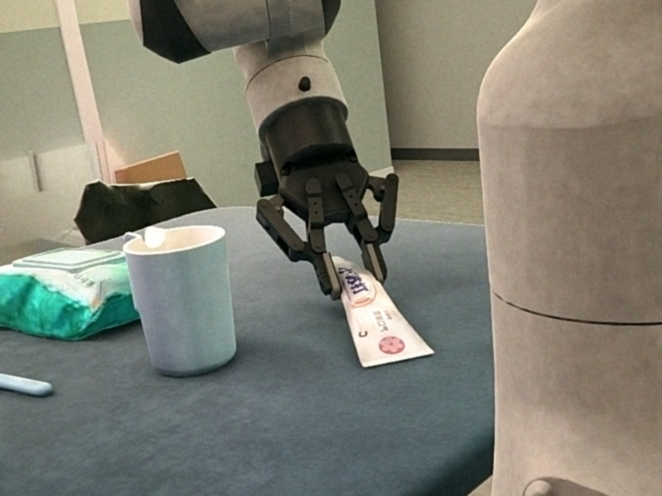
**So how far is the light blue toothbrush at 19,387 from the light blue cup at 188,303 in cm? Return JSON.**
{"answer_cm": 15.3}

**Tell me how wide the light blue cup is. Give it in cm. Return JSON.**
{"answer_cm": 7.5}

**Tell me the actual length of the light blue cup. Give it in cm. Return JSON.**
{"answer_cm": 12.3}

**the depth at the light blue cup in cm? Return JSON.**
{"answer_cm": 66.3}

